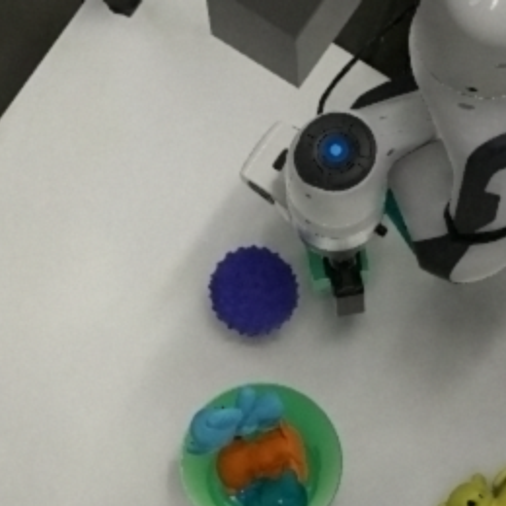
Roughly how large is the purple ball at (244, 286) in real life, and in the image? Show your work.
True size ≈ 8.4 cm
Edges: (214, 271), (293, 311)
Size in pixels = √((293 - 214)² + (311 - 271)²) = 89 px
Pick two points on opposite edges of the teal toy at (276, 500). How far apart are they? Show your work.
True size ≈ 6.0 cm
Edges: (243, 500), (307, 500)
Size in pixels = 307 - 243 = 64 px
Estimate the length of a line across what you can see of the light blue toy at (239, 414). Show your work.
True size ≈ 9.1 cm
Edges: (190, 435), (280, 398)
Size in pixels = √((280 - 190)² + (435 - 398)²) = 97 px
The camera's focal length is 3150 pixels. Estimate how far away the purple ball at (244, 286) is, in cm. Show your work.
Distance = focal length · true size / size in pixels = 3150 · 8.4 / 89 = 297.3 cm
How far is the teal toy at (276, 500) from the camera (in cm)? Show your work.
Distance = focal length · true size / size in pixels = 3150 · 6.0 / 64 = 295.3 cm
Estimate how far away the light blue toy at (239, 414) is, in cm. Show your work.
Distance = focal length · true size / size in pixels = 3150 · 9.1 / 97 = 295.5 cm
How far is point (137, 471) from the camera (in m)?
3.01
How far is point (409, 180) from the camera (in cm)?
269.6
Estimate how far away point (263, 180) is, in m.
2.82
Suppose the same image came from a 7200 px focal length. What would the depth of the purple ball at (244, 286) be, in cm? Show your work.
Distance = focal length · true size / size in pixels = 7200 · 8.4 / 89 = 679.6 cm
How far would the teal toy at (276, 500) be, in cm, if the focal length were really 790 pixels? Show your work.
Distance = focal length · true size / size in pixels = 790 · 6.0 / 64 = 74.1 cm
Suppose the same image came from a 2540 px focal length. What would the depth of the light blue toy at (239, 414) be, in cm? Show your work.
Distance = focal length · true size / size in pixels = 2540 · 9.1 / 97 = 238.3 cm
